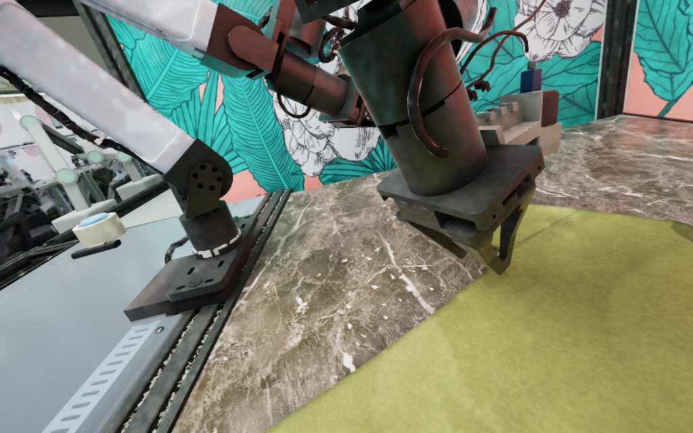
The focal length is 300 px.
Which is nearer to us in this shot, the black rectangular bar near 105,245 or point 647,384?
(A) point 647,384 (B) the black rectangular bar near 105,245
A
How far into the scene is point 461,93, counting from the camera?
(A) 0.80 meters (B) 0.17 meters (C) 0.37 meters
B
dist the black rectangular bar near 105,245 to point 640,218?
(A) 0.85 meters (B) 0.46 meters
A
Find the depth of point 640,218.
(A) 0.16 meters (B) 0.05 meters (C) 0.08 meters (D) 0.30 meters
D
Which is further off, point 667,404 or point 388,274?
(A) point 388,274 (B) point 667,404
A
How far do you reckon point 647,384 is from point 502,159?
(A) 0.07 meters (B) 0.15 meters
B
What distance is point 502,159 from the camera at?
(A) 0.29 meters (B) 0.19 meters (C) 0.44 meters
B
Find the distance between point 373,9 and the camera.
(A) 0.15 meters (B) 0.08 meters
A
